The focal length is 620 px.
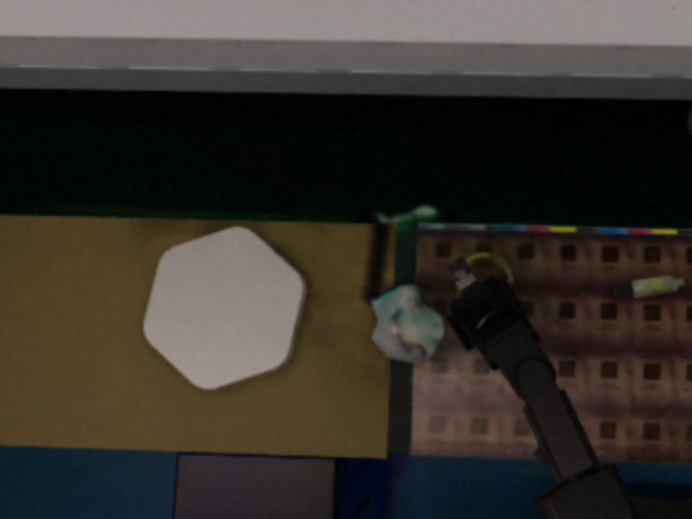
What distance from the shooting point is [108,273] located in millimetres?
1107

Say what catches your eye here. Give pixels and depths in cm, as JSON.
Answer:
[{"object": "crumpled pale rag", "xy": [400, 309], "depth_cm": 94.7}]

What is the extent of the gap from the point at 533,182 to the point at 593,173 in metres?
0.100

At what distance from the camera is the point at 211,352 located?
102.6 centimetres

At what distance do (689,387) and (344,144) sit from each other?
0.686m

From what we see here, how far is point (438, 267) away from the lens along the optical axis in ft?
3.271

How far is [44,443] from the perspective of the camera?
1076mm

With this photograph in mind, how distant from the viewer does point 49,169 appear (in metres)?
1.181

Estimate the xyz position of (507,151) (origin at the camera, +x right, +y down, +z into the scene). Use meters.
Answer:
(0.273, -0.178, 1.023)

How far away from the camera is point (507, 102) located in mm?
1038

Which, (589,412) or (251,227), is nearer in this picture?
(589,412)

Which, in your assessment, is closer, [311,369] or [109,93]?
[311,369]

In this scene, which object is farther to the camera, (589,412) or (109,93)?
(109,93)

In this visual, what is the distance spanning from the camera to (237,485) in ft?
4.266

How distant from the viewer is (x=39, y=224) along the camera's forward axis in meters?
1.147

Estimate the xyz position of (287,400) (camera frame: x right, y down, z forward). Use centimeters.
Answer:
(-8.5, 22.6, 100.7)

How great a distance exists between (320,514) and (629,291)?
29.87 inches

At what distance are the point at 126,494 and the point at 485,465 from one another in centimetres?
102.6
